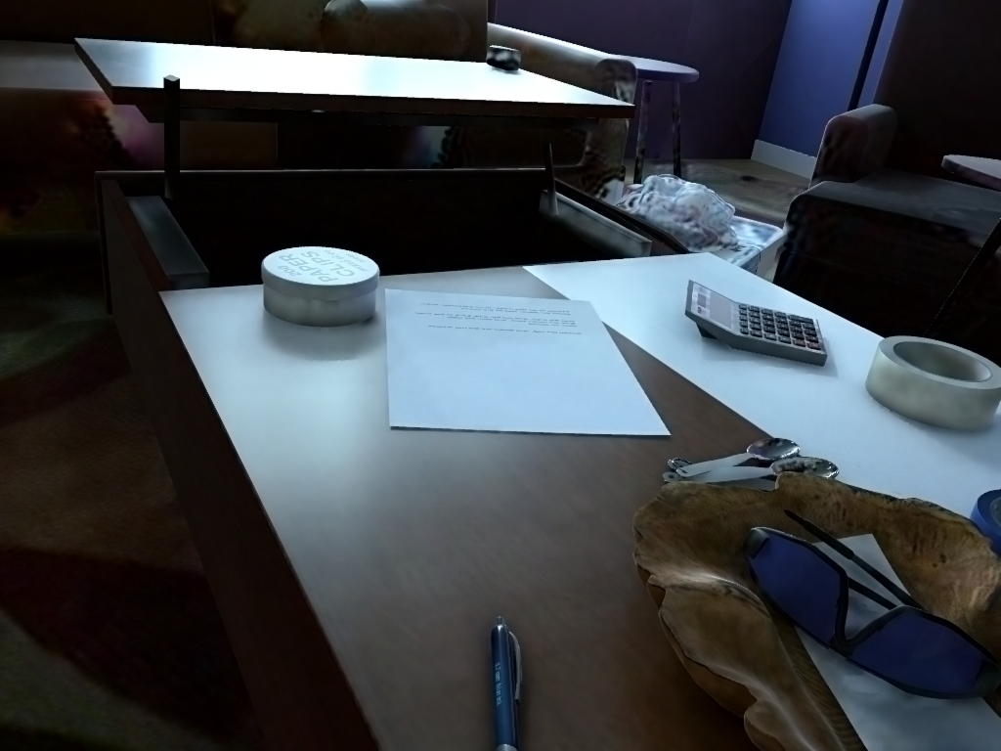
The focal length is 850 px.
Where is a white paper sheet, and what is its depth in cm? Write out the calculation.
Location: (436, 364)
Edges: (387, 357), (629, 368)
Size in the image = sqrt((629 - 387)^2 + (368 - 357)^2) = 242 px
Real size ≈ 21.5 cm
Distance from the camera = focal length * real size / size in the image = 850 * 21.5 / 242 = 75.5 cm
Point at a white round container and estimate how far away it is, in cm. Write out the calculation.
Location: (332, 309)
Edges: (264, 303), (375, 308)
Size in the image = sqrt((375 - 264)^2 + (308 - 303)^2) = 111 px
Real size ≈ 10.1 cm
Distance from the camera = focal length * real size / size in the image = 850 * 10.1 / 111 = 77.3 cm
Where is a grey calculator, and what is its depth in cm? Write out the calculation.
Location: (729, 323)
Edges: (685, 306), (825, 350)
Size in the image = sqrt((825 - 685)^2 + (350 - 306)^2) = 147 px
Real size ≈ 14.1 cm
Distance from the camera = focal length * real size / size in the image = 850 * 14.1 / 147 = 81.5 cm
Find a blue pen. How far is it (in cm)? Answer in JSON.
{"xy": [509, 729], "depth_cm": 37.9}
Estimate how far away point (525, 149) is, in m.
1.77
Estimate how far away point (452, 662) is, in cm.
42.4
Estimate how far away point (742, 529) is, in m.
0.50
